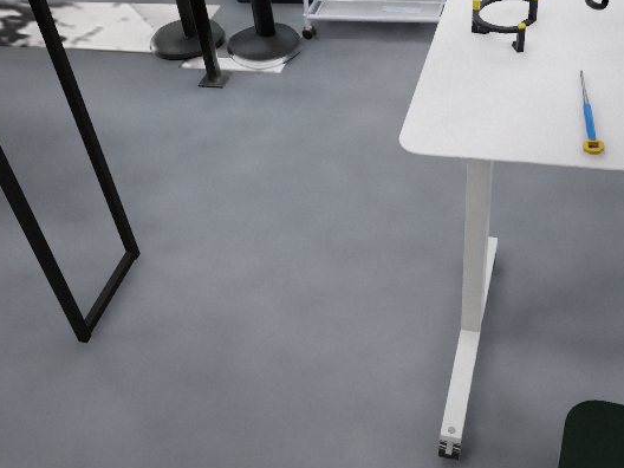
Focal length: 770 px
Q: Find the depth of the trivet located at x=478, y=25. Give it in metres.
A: around 1.26 m
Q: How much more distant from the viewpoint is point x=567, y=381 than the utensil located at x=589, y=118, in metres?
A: around 0.63 m
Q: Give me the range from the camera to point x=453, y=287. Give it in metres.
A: around 1.97 m
